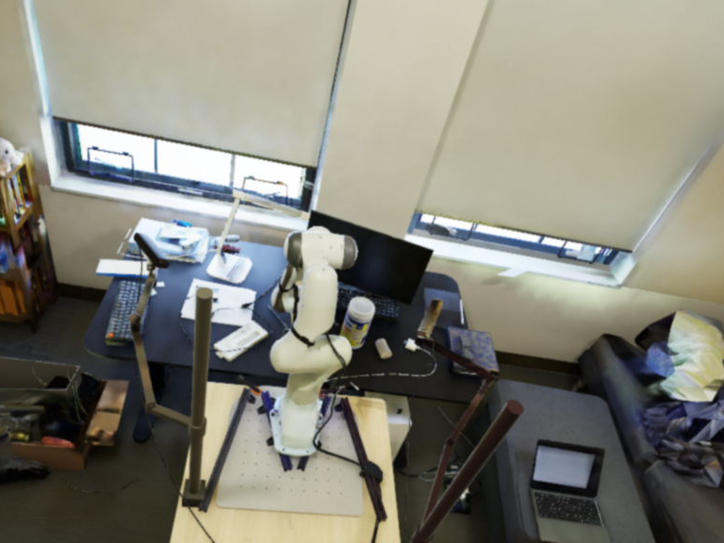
Where along the depth axis is the laptop near 581,516, counting from the camera? Answer: 2.22 meters.
So how far away from us is the plush toy near 1,156 in this picture? Answer: 2.20 meters.
Estimate depth: the white printed papers near 233,317. Answer: 2.20 meters.
How far off is the wipes canister near 363,310 from whoever took this picture? Answer: 2.12 meters.
What depth does the camera see the white desk lamp near 212,271 at? Answer: 2.37 meters.
Q: distance between the plush toy near 1,156 and pixel 379,350? Answer: 1.80 meters.
I'm wondering how far the wipes canister near 363,310 is from the white desk lamp near 212,271. Answer: 0.74 meters.
